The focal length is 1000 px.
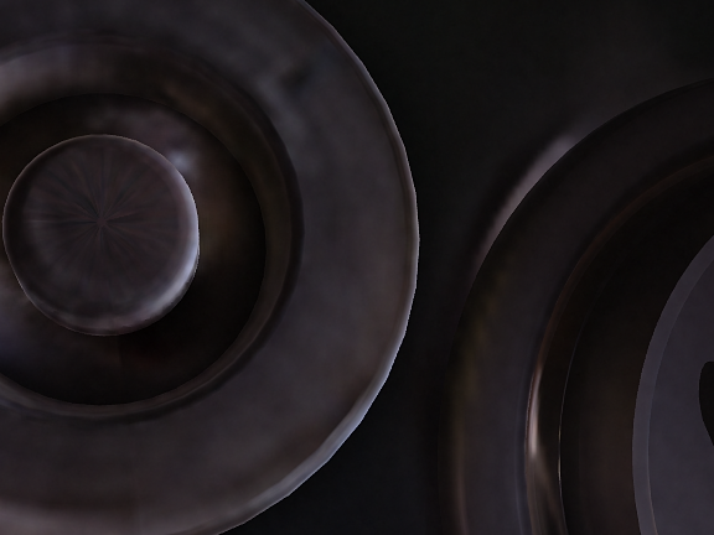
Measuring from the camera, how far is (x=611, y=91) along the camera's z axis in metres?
0.281

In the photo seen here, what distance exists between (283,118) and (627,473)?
114 mm

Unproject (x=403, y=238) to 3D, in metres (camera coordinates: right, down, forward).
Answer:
(0.011, -0.007, 0.231)

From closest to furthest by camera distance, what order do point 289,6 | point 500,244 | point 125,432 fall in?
1. point 125,432
2. point 289,6
3. point 500,244

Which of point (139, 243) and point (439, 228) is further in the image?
point (439, 228)

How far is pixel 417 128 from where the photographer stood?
0.877ft

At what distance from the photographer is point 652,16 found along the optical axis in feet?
0.942

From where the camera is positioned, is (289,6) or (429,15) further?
(429,15)

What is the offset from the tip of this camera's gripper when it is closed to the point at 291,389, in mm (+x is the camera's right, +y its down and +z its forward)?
(-6, 15, 85)

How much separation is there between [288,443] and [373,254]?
4.7 centimetres

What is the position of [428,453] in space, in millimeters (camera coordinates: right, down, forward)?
(18, 47, 254)

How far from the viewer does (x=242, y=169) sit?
254mm

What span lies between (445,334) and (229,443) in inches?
2.75

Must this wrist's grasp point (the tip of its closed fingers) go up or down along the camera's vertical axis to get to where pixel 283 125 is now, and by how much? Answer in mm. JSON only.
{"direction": "up", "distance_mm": 44}

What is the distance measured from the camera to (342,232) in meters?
0.228

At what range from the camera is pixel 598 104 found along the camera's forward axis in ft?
0.916

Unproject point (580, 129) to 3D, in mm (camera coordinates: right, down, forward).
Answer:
(62, -38, 277)

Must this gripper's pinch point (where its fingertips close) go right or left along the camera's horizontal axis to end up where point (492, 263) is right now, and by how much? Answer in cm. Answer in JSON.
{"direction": "right", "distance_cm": 4.4}

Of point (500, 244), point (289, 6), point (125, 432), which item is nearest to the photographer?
point (125, 432)

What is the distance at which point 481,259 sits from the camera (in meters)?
0.265

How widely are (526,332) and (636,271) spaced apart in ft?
0.112

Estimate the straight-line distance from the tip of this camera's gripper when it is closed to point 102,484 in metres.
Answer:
0.093

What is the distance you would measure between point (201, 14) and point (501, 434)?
12.2 centimetres

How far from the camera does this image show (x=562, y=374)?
252 mm

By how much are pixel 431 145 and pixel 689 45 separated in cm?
8.5

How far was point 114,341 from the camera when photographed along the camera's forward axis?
24.1 cm
